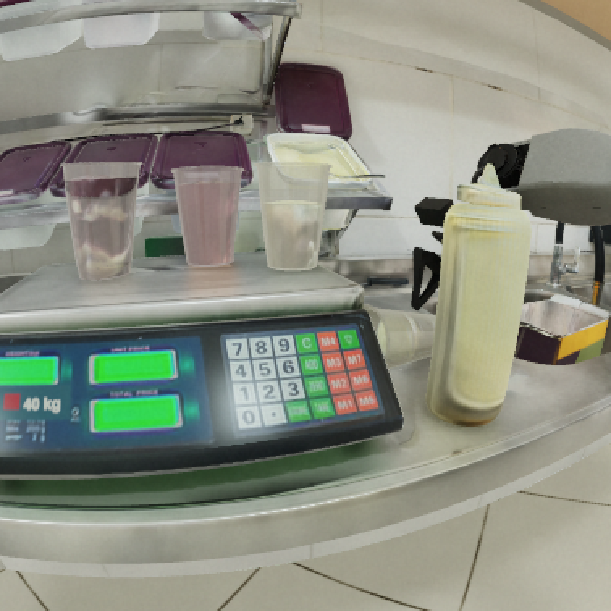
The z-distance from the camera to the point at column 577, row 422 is 30 centimeters.
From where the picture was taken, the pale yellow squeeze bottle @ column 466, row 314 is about 29 centimeters away.
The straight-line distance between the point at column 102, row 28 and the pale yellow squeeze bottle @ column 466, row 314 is 57 centimeters.
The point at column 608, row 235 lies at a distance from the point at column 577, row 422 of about 93 centimeters.
